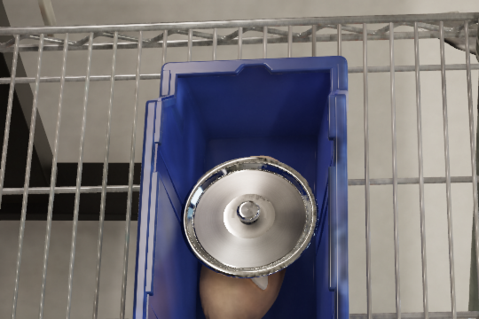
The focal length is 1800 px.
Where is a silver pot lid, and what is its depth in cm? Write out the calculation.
Pixel: (259, 198)
Endpoints: (180, 217), (318, 217)
Apparent size = 318 - 180 = 138 px
Real size ≈ 9.9 cm
Depth = focal length * real size / apparent size = 1800 * 9.9 / 138 = 129.1 cm
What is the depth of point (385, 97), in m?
2.26
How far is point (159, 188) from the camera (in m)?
1.22
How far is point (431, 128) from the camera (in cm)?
223.0
